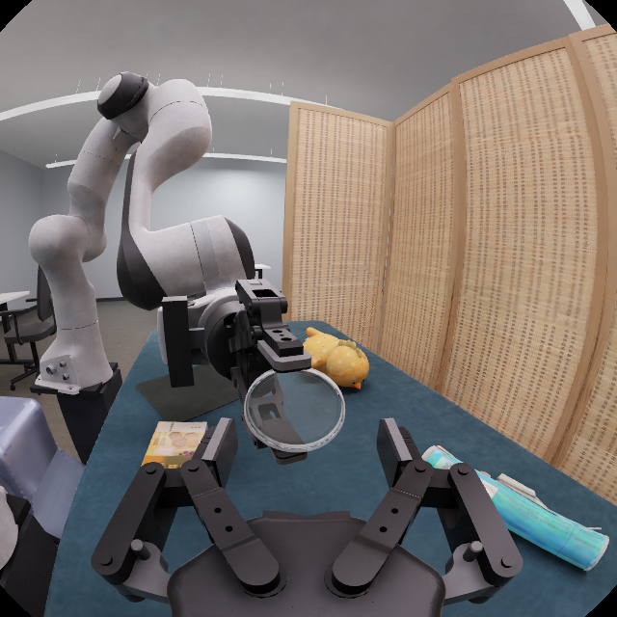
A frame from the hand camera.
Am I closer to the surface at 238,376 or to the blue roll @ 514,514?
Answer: The surface at 238,376.
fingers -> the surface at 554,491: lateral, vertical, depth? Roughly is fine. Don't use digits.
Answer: Right thirty-seven centimetres; down twenty-two centimetres; forward five centimetres.
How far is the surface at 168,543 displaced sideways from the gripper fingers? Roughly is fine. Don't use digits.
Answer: Left sixteen centimetres.
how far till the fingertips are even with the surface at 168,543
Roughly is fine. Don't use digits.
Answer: Two centimetres.
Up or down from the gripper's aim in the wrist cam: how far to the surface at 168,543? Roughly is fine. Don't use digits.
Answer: Down twenty centimetres.
